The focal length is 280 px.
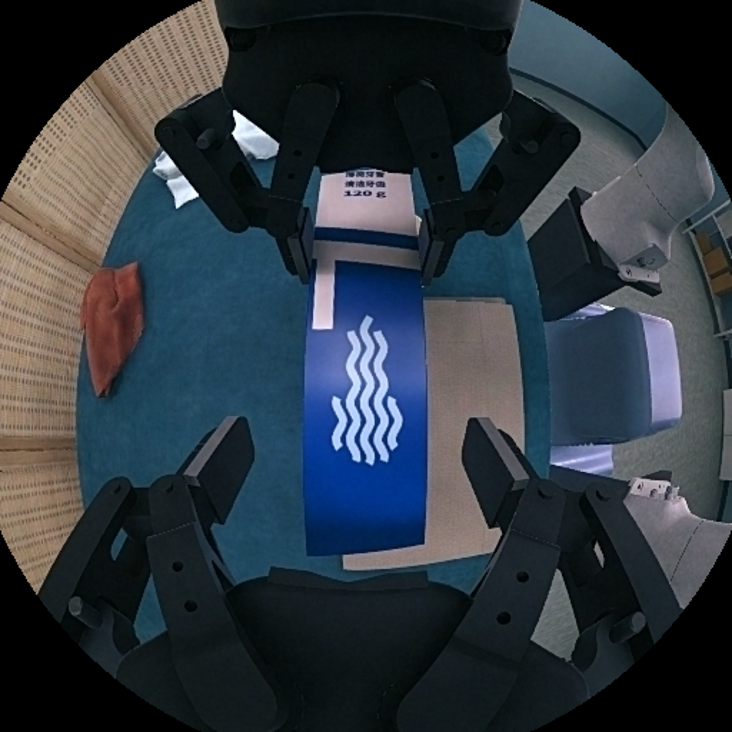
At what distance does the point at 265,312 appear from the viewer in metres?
0.294

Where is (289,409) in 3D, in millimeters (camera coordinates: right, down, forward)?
(-80, 45, 278)

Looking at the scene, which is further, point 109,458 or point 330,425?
point 109,458

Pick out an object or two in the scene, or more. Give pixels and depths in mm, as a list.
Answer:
- toothpaste box (388,413): 116 mm
- reddish-brown cloth (107,310): 246 mm

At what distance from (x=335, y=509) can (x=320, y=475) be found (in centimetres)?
1.7

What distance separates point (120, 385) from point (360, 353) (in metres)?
0.374

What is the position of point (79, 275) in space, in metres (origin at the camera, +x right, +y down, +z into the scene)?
(-0.738, -0.234, 0.406)

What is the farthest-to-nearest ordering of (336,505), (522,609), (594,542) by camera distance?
1. (594,542)
2. (336,505)
3. (522,609)

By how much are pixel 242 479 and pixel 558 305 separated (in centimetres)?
64.2

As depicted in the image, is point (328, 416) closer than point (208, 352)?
Yes

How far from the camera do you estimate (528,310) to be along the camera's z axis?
300 mm

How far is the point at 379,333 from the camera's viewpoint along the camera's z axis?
4.77 inches

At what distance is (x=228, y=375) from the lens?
282mm

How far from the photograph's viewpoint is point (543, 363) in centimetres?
29.0

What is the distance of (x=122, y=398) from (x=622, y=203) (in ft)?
2.500

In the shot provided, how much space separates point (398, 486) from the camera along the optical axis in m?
0.111

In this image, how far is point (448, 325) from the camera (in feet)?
0.958

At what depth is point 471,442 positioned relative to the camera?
0.095 m
